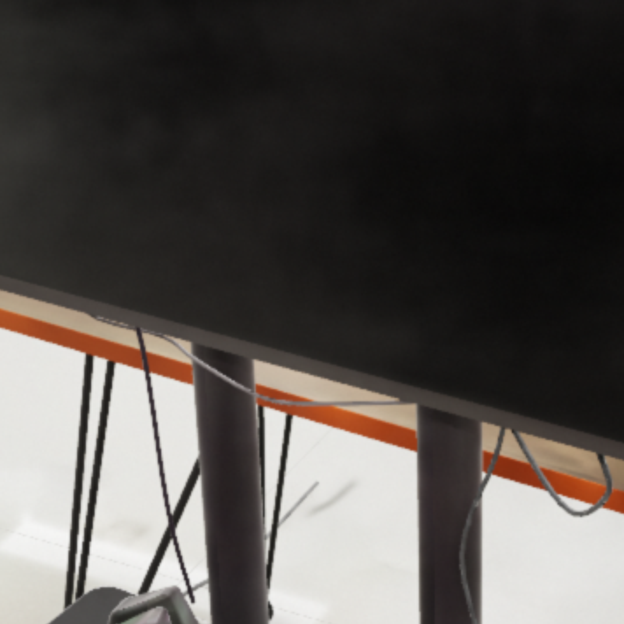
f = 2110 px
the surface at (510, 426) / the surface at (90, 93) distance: 0.36 m
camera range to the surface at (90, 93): 1.43 m
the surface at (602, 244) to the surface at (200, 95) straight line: 0.29 m
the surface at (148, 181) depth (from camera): 1.44 m
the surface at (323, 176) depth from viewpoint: 1.35 m
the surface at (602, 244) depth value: 1.26 m
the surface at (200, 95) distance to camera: 1.38 m
